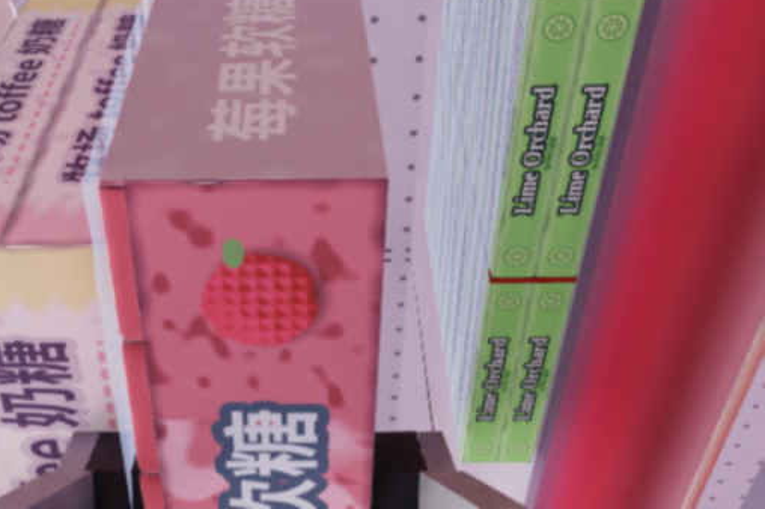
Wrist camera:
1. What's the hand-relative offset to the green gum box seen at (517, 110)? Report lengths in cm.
5.2 cm right, 6.3 cm up, 2.9 cm forward
